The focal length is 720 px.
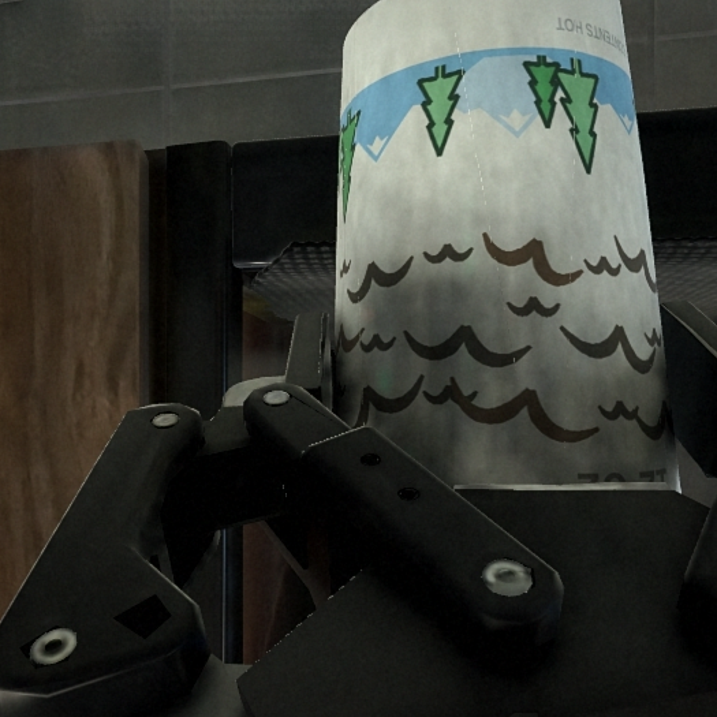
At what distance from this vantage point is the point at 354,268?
14.6cm

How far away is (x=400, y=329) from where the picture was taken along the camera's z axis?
135 millimetres

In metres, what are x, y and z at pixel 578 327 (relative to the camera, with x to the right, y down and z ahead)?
(0.038, -0.005, 0.130)

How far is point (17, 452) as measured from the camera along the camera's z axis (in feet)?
0.892

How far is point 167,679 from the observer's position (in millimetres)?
75

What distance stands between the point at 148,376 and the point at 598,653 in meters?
0.238

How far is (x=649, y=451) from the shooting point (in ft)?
0.437

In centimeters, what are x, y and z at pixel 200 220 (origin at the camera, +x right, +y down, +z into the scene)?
(-6.2, -5.4, 28.4)

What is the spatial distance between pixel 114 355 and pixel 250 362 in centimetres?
11.8

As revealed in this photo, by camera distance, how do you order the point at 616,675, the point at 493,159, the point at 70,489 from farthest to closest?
the point at 70,489, the point at 493,159, the point at 616,675

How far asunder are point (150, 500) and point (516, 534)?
5.0cm

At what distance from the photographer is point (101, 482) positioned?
0.331 ft

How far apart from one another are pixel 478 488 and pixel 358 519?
22 millimetres

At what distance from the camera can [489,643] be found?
0.242ft

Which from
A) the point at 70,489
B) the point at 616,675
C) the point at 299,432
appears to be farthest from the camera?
the point at 70,489

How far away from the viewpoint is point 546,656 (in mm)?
74

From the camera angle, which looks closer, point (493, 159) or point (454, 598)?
point (454, 598)

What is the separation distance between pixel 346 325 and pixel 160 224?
169mm

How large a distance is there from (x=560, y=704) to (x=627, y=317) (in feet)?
0.273

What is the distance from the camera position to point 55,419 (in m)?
0.271

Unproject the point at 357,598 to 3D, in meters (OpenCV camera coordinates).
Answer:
(0.000, 0.029, 0.085)

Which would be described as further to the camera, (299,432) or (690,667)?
(299,432)

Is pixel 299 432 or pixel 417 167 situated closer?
pixel 299 432
